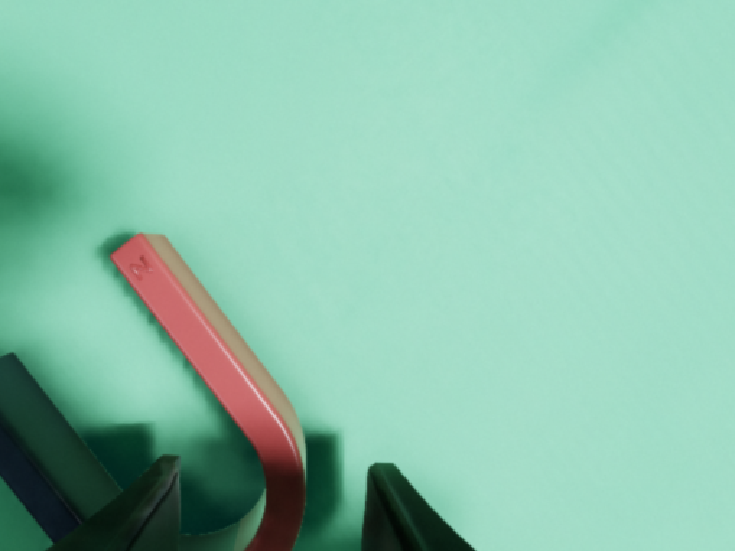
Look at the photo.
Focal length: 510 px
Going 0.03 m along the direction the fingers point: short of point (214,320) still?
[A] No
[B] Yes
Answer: A
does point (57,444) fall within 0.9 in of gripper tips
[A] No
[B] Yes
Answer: A
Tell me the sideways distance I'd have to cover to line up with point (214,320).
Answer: 1.4 cm to the left
